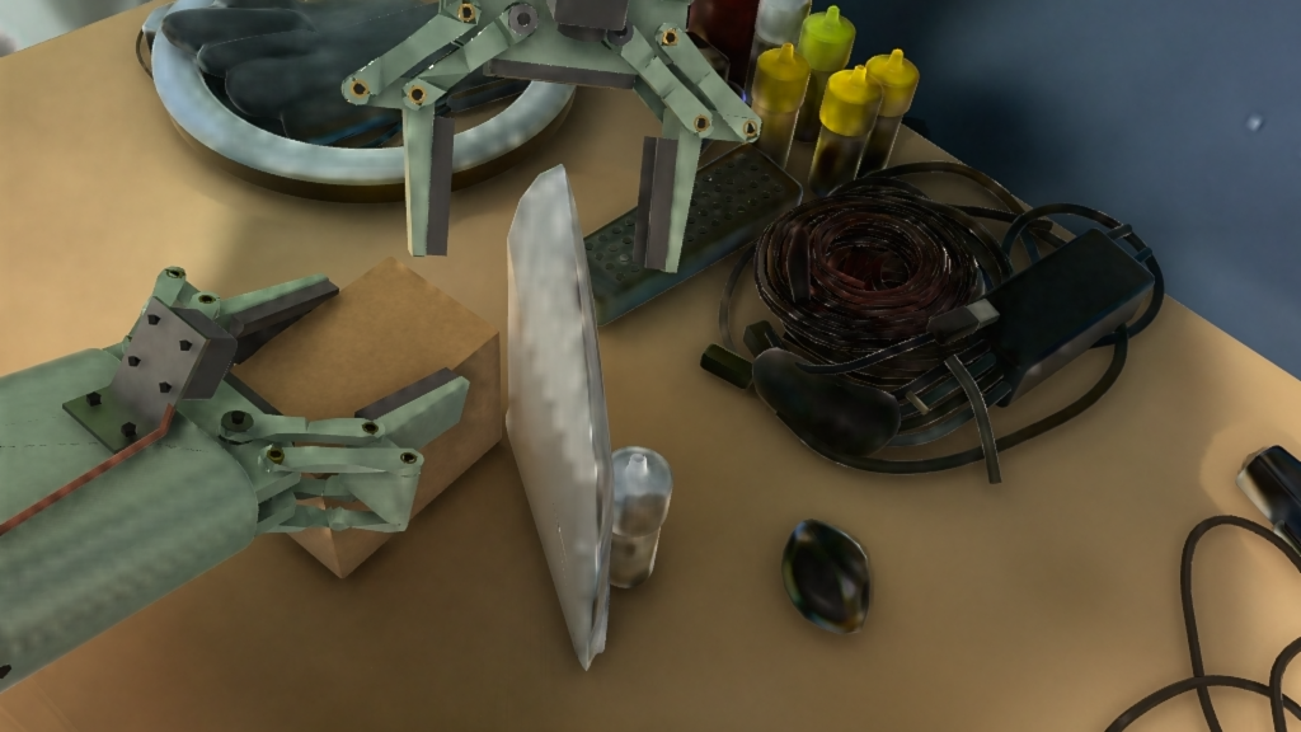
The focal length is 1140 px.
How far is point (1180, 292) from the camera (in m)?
0.722
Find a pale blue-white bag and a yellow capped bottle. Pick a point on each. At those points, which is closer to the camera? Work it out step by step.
Pale blue-white bag: pixel (560, 393), depth ≈ 39.1 cm
Yellow capped bottle: pixel (846, 127), depth ≈ 62.4 cm
Compare the depths: 39.1 < 62.4
Answer: pale blue-white bag
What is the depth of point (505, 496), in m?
0.524
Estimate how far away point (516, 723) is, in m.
0.457
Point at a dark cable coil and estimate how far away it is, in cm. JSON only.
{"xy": [808, 308], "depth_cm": 55.9}
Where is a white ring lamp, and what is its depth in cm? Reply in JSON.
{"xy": [357, 165], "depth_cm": 61.7}
